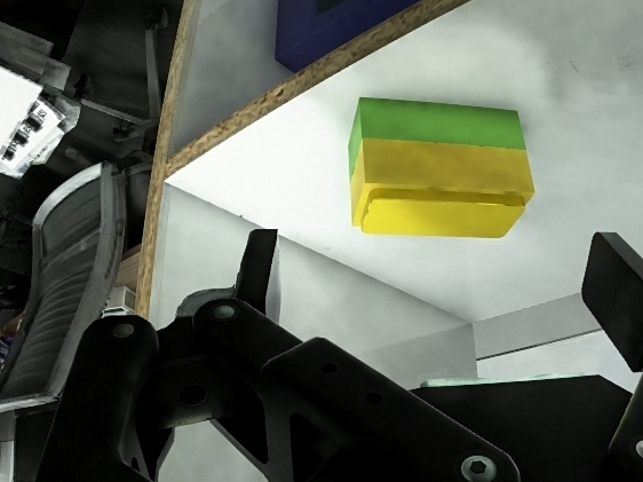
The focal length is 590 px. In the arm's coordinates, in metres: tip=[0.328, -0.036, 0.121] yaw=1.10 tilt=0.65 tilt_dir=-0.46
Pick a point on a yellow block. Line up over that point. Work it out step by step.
Yellow block: pixel (401, 194)
Spot straight below the gripper: (410, 56)
Offset right in the picture ≈ -0.003 m
Offset up in the picture ≈ -0.026 m
Picture right, in the arm's axes = (cos(yaw), sin(yaw)) = (cos(1.10), sin(1.10)) = (0.454, 0.891)
Picture up, in the arm's axes = (-sin(yaw), cos(yaw)) = (-0.891, 0.454)
Move = offset right × picture right + offset up × picture up = -0.003 × (0.454, 0.891) + (-0.026) × (-0.891, 0.454) = (0.022, -0.014) m
New position = tip + move = (0.328, -0.036) + (0.022, -0.014) = (0.350, -0.050) m
Length of the move = √(0.022² + (-0.014)²) = 0.026 m
Lined up before moving (within 0.02 m)? 0.026 ≥ 0.02, so no
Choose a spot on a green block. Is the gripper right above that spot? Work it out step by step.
Green block: pixel (428, 125)
Spot straight below the gripper: (410, 56)
Offset right in the picture ≈ 0.009 m
Offset up in the picture ≈ -0.025 m
Picture right, in the arm's axes = (cos(yaw), sin(yaw)) = (cos(1.10), sin(1.10)) = (0.454, 0.891)
Picture up, in the arm's axes = (-sin(yaw), cos(yaw)) = (-0.891, 0.454)
Move = offset right × picture right + offset up × picture up = 0.009 × (0.454, 0.891) + (-0.025) × (-0.891, 0.454) = (0.026, -0.003) m
New position = tip + move = (0.328, -0.036) + (0.026, -0.003) = (0.354, -0.039) m
Length of the move = √(0.026² + (-0.003)²) = 0.026 m
Lined up (within 0.02 m)? 0.026 ≥ 0.02, so no
